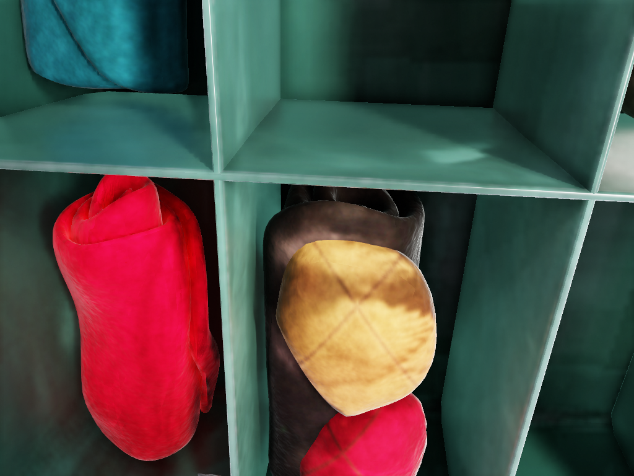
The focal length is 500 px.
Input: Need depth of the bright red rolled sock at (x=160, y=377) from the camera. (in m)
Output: 0.124 metres
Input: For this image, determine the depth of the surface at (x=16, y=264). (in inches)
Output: 4.7 inches
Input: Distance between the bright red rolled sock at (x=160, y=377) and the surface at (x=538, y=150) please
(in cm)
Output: 10.1 centimetres
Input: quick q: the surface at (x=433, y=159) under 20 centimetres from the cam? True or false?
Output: true
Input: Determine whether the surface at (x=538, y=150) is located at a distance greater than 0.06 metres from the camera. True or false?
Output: true
